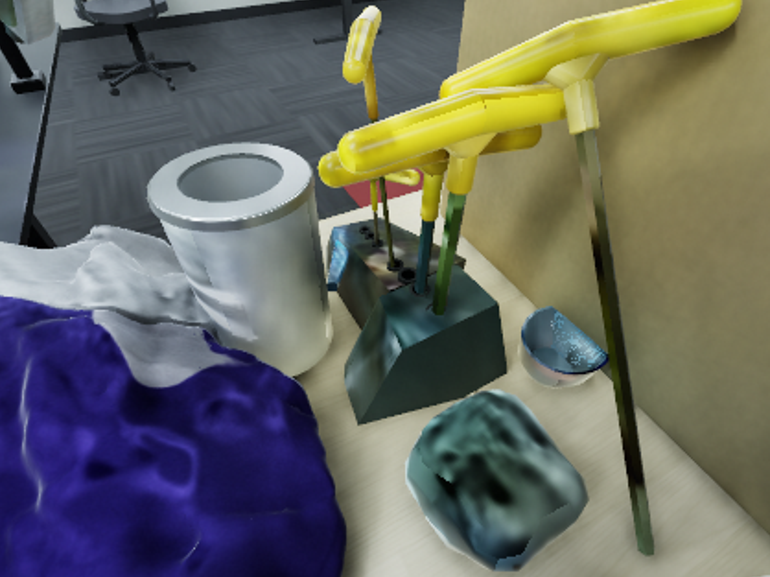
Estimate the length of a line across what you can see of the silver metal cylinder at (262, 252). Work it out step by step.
Actual size ≈ 17.1 cm
Edge pixels: (210, 147), (317, 361)
Size in the image = √((317 − 210)² + (361 − 147)²) = 239 px
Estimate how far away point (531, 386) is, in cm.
32.2
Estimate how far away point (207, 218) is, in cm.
21.5
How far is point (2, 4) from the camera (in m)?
0.242
